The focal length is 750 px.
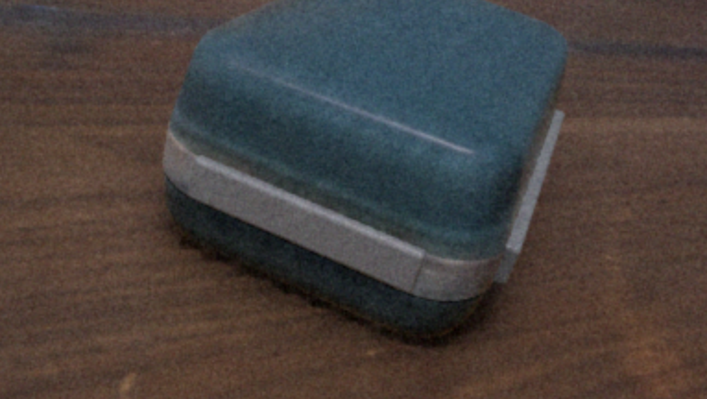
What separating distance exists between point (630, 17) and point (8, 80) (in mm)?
382

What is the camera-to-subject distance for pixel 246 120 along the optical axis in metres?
0.151

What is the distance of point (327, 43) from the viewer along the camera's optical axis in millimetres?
163

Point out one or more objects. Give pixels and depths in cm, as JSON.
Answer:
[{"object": "teal case", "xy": [383, 211], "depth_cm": 14.8}]

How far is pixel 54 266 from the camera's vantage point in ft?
0.516

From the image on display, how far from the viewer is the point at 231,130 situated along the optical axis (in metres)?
0.153

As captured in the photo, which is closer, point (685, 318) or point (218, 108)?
point (218, 108)

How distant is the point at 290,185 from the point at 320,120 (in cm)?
1.5

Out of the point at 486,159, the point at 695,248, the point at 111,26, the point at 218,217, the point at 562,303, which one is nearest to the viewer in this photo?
the point at 486,159

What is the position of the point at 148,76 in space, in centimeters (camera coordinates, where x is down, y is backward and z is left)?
(-3.9, -24.0, 6.5)

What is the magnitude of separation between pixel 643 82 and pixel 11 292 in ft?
1.015

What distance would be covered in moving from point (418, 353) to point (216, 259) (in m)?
0.050

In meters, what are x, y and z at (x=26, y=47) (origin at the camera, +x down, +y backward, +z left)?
(-0.048, -0.236, 0.102)

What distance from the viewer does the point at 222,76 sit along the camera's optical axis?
0.150m

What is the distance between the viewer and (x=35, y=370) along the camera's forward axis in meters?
0.134

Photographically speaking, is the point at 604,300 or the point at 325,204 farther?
the point at 604,300

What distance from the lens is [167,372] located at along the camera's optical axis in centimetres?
14.1

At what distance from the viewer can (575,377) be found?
6.64 inches
